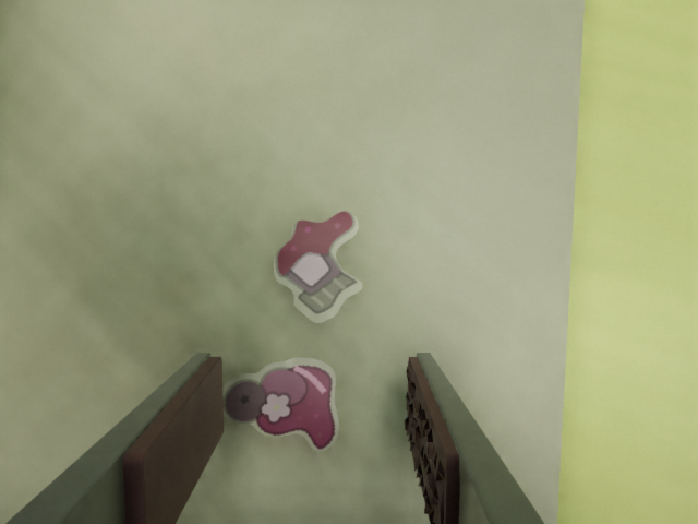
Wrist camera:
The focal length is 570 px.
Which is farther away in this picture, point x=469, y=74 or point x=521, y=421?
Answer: point x=469, y=74
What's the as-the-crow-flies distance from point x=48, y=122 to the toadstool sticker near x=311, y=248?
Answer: around 94 millimetres
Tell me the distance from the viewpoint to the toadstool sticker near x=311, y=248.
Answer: around 173 millimetres
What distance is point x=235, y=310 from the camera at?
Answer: around 170 millimetres
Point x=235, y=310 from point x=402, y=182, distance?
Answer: around 65 millimetres
